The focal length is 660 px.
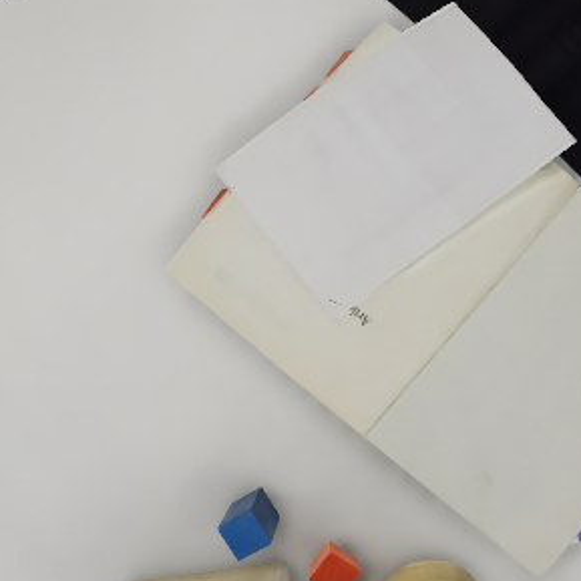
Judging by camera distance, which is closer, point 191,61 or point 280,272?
point 280,272

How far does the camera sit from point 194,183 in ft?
1.680

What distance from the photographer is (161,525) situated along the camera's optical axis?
51.5cm

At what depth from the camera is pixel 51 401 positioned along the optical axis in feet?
1.716

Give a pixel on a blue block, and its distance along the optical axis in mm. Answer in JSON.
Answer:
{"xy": [240, 519], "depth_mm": 448}

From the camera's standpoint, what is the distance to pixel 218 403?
0.510 m

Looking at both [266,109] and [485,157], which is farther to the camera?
[266,109]

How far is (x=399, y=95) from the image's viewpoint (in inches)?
17.96

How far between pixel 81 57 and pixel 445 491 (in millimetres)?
451

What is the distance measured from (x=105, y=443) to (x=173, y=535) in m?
0.094

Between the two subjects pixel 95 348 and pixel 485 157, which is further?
pixel 95 348

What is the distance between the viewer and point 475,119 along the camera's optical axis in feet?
1.481

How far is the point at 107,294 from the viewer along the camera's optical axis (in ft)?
1.700

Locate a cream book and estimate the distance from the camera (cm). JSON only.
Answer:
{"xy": [529, 405], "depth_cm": 44.5}

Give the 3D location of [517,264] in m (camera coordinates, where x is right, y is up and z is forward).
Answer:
(0.159, 0.021, 0.450)

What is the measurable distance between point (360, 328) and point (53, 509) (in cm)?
30.5

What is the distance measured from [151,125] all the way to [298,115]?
0.127 metres

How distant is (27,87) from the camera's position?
1.724ft

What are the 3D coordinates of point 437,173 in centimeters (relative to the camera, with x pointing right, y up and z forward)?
(10.0, 8.3, 45.3)

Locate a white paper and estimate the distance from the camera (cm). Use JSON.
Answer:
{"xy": [380, 119], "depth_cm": 45.7}
